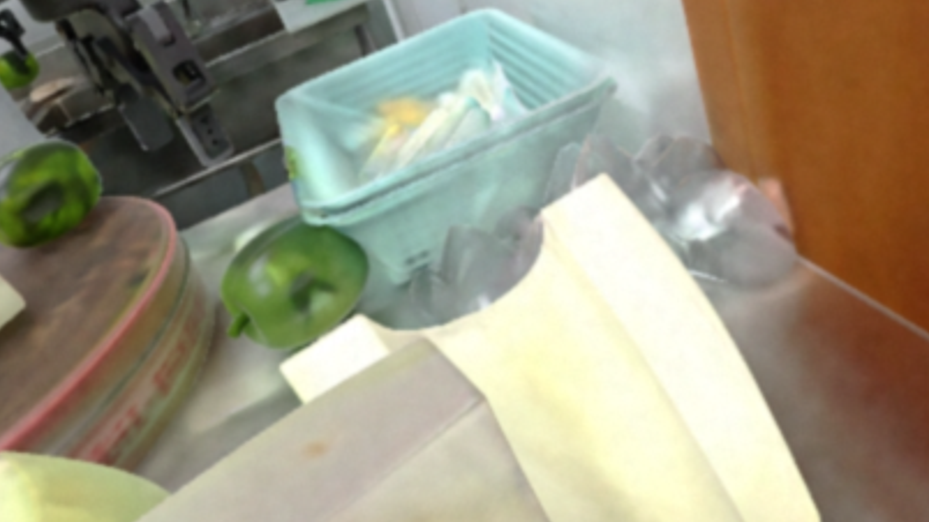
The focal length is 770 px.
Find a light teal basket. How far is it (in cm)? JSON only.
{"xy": [352, 112], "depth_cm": 79.8}
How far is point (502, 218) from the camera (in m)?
0.509
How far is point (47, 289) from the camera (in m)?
0.591
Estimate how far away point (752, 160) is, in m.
0.469
